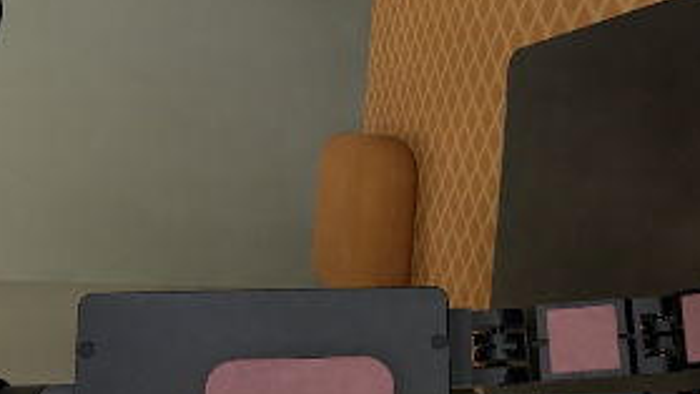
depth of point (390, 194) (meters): 1.929
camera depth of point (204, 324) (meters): 0.326
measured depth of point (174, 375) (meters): 0.323
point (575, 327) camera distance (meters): 0.324
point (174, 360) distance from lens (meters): 0.324
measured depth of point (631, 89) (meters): 0.537
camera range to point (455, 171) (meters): 1.768
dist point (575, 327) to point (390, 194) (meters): 1.606
